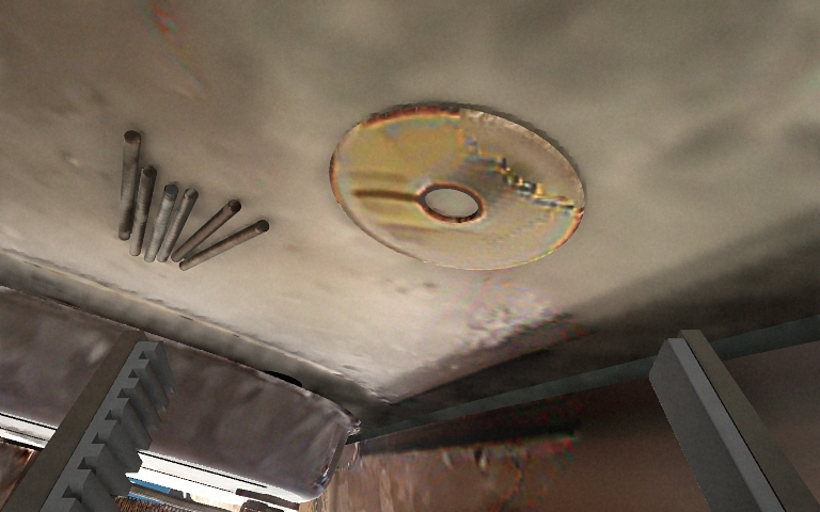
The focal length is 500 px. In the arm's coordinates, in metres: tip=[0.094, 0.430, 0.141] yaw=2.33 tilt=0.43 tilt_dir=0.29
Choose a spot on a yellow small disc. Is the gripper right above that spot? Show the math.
Yellow small disc: at (500, 181)
Spot straight below the gripper: (456, 150)
Offset right in the picture ≈ 0.012 m
Offset up in the picture ≈ -0.008 m
Picture right, in the arm's axes = (cos(yaw), sin(yaw)) = (cos(2.33), sin(2.33)) = (-0.688, 0.725)
Picture up, in the arm's axes = (-sin(yaw), cos(yaw)) = (-0.725, -0.688)
Move = offset right * picture right + offset up * picture up = 0.012 * (-0.688, 0.725) + (-0.008) * (-0.725, -0.688) = (-0.002, 0.014) m
Target = tip + move = (0.094, 0.430) + (-0.002, 0.014) = (0.092, 0.444) m
Length of the move = sqrt((-0.002)^2 + 0.014^2) = 0.014 m
Lined up (within 0.02 m)? 0.014 < 0.02, so yes
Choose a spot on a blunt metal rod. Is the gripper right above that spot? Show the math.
Blunt metal rod: at (135, 138)
Spot straight below the gripper: (456, 150)
Offset right in the picture ≈ -0.092 m
Offset up in the picture ≈ -0.016 m, ignoring height (the point only appears above the landing spot because of the viewpoint)
Picture right, in the arm's axes = (cos(yaw), sin(yaw)) = (cos(2.33), sin(2.33)) = (-0.688, 0.725)
Picture up, in the arm's axes = (-sin(yaw), cos(yaw)) = (-0.725, -0.688)
Move = offset right * picture right + offset up * picture up = -0.092 * (-0.688, 0.725) + (-0.016) * (-0.725, -0.688) = (0.075, -0.056) m
Target = tip + move = (0.094, 0.430) + (0.075, -0.056) = (0.169, 0.374) m
Length of the move = sqrt(0.075^2 + (-0.056)^2) = 0.094 m
Lined up (within 0.02 m)? 0.094 >= 0.02, so no
